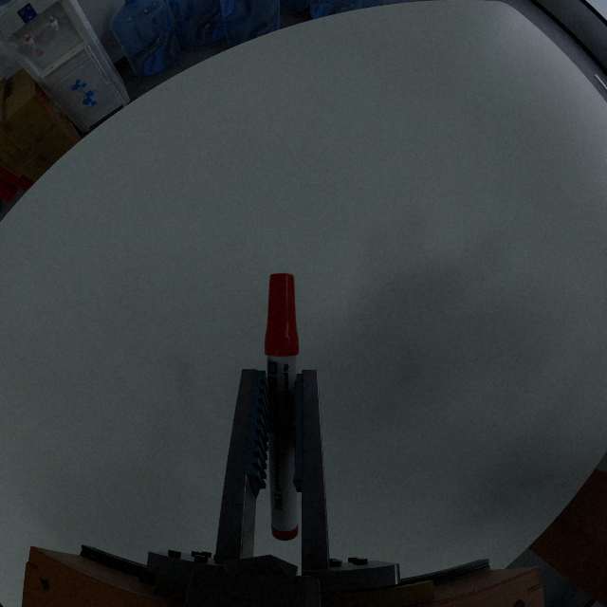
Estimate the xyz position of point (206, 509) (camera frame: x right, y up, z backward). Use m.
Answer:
(-0.083, -0.177, -0.209)

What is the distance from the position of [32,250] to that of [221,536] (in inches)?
13.00

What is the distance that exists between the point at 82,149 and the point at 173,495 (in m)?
0.361

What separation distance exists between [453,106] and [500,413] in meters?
0.328

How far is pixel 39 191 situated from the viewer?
0.769 feet

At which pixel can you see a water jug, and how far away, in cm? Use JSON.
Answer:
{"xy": [145, 21], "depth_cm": 74.9}

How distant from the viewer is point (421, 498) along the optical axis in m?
0.218

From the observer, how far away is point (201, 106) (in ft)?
0.823

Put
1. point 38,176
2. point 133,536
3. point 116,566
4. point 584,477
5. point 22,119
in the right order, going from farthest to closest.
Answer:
point 38,176, point 22,119, point 584,477, point 133,536, point 116,566

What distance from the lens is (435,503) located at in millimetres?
217

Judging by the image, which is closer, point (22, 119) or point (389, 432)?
point (389, 432)

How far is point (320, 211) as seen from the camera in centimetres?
24.2

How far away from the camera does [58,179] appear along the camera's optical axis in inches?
9.32

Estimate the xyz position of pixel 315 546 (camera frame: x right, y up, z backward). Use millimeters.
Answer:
(3, -69, -67)

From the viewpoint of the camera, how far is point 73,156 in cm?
24.0

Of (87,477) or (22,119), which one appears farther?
(22,119)

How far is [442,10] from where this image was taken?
0.297 meters

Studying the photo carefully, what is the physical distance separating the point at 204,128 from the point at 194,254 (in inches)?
5.09

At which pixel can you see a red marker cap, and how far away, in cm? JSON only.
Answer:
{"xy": [280, 340], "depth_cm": 11.6}
